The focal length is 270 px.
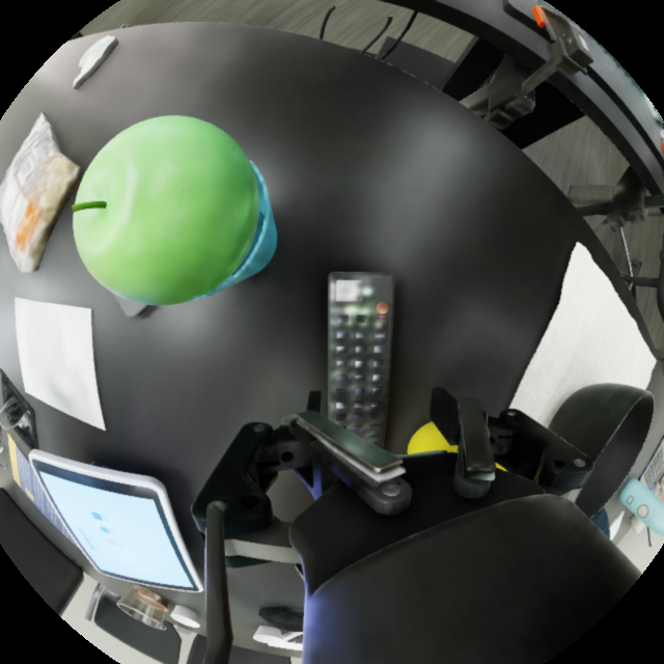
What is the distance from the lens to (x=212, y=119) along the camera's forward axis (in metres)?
0.17

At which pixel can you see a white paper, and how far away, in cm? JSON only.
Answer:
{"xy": [58, 337], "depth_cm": 19.2}

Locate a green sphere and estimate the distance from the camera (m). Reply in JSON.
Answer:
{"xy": [183, 200], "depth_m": 0.063}

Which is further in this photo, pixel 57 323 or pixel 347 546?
pixel 57 323

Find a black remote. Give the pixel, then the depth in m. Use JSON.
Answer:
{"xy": [356, 340], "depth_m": 0.182}

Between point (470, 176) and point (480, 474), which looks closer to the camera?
point (480, 474)

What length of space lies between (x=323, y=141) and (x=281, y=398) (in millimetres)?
208

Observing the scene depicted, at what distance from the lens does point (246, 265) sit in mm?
110

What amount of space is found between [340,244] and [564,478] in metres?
0.19

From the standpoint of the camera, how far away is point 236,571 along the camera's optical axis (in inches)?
10.32

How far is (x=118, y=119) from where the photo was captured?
15.5 cm

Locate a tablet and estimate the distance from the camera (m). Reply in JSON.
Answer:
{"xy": [146, 532], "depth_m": 0.196}

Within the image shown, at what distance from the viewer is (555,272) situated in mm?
200

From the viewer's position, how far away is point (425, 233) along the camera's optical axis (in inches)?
7.54

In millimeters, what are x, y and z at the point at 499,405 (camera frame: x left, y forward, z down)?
(-162, 222, 71)

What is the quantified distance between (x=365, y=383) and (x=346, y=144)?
18.3cm

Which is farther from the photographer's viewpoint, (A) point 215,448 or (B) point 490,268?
(A) point 215,448

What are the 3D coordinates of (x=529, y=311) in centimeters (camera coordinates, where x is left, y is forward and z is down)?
(-18.4, 20.6, -1.9)

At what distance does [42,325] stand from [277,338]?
0.30 metres

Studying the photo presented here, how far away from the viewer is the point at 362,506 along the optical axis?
6.7 cm

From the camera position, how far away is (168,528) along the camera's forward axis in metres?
0.20

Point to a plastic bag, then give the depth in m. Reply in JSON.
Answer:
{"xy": [66, 186], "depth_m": 0.153}
